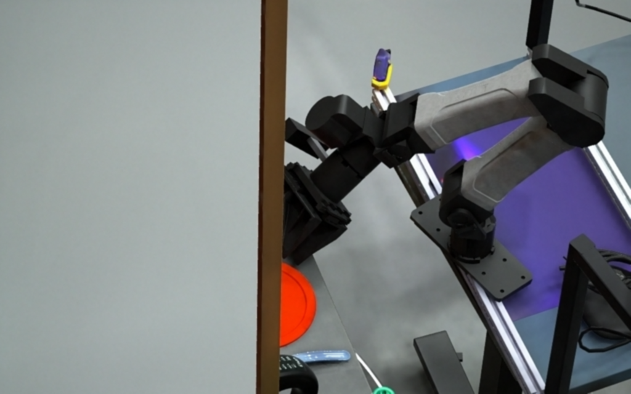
Input: If I'm looking through this camera, how far away is the spot at pixel (449, 284)?
Output: 4.58 m or so.
Input: Can you tell how much farther the camera is from the spot at pixel (452, 331) than from the spot at pixel (154, 298)?
Output: Roughly 2.31 m farther from the camera.
Input: Please report the distance between the lens and the spot at pixel (244, 109).
Output: 2.05 m.
Input: Give the depth of the spot at pixel (243, 309) relative to the camera.
Output: Looks like 2.26 m.
Input: Compare the depth of the spot at pixel (328, 361) and the spot at pixel (26, 132); which is closer to the camera?
Output: the spot at pixel (26, 132)
